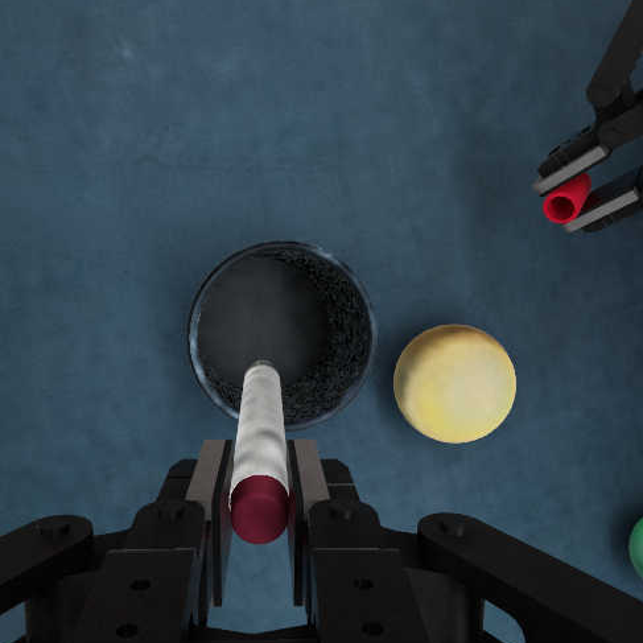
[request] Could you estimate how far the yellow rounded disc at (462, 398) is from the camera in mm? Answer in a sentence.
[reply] I'd say 326 millimeters.
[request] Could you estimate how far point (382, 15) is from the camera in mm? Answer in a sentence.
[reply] I'd say 374 millimeters.
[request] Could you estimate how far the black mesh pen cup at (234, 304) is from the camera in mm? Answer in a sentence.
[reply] I'd say 364 millimeters.
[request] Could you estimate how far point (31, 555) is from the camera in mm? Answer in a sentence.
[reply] I'd say 93 millimeters.
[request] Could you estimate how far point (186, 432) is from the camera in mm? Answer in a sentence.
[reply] I'd say 364 millimeters.
